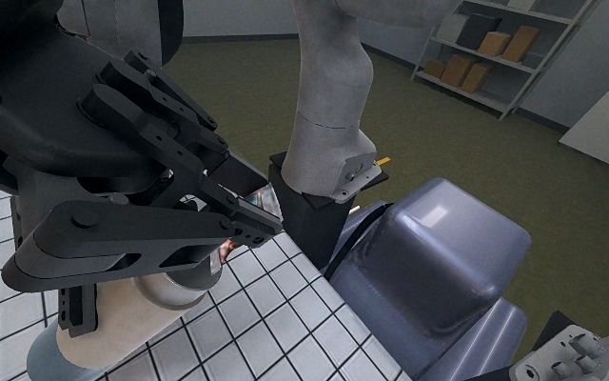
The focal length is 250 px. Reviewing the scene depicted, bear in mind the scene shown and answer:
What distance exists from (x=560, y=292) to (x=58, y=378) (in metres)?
1.869

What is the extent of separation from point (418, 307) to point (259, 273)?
0.313 metres

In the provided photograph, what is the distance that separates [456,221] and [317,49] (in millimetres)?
363

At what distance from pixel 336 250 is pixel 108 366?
2.184 feet

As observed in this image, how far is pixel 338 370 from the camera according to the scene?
0.909ft

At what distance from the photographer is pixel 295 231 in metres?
0.523

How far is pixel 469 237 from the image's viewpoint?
41.0 centimetres

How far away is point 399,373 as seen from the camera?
283mm

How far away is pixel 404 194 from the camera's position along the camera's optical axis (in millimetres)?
1635

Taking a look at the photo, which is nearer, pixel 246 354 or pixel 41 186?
pixel 41 186

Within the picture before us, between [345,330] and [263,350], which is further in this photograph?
[345,330]

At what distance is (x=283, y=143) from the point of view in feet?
6.129

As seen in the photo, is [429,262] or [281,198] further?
[281,198]

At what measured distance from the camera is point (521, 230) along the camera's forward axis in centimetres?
44.2

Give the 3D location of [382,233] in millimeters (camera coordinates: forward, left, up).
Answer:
(464, -146, -81)

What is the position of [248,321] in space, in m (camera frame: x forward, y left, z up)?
(0.300, 0.068, -0.159)

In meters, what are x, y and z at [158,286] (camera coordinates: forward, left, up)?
(0.157, 0.093, -0.061)

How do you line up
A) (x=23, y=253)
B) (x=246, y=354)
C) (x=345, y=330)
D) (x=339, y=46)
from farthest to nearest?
(x=339, y=46) → (x=345, y=330) → (x=246, y=354) → (x=23, y=253)

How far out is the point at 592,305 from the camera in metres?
1.226

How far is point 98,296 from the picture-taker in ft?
0.558

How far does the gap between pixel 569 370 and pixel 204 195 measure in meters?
0.422

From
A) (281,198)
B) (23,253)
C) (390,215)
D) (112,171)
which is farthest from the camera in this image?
(281,198)

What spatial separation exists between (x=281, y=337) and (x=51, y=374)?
0.198 meters
